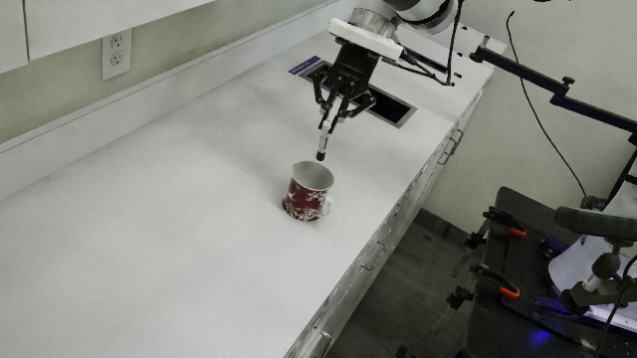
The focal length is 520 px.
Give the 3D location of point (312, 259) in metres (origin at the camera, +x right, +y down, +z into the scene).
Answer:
(-0.013, 0.158, 1.034)

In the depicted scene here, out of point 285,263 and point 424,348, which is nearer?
point 285,263

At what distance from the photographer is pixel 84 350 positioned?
0.78m

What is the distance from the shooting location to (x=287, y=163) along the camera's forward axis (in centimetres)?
124.4

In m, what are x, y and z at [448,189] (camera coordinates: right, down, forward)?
(0.595, 0.048, 2.399)

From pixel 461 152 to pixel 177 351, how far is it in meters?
1.74

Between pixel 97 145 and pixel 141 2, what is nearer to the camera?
pixel 141 2

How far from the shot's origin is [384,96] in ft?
5.39

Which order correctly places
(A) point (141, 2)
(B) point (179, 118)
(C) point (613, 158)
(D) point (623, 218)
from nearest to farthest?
1. (A) point (141, 2)
2. (D) point (623, 218)
3. (B) point (179, 118)
4. (C) point (613, 158)

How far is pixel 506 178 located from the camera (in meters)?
2.24

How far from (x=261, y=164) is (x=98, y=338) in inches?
21.32

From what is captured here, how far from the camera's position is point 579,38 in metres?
1.86

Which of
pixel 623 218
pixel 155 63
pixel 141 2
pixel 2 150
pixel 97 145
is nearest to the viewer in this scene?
pixel 141 2

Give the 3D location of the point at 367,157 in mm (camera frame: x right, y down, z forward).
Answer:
(127, -55, 1352)

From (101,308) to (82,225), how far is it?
0.19 metres

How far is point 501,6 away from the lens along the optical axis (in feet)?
6.34

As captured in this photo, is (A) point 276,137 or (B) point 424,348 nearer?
(A) point 276,137

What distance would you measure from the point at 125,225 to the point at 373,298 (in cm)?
135.6

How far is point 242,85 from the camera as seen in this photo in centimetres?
145.8

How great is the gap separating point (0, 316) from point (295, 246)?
50.9 cm

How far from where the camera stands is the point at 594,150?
6.601 ft

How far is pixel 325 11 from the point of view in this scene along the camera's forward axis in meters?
1.82

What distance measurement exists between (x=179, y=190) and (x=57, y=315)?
35.2 cm
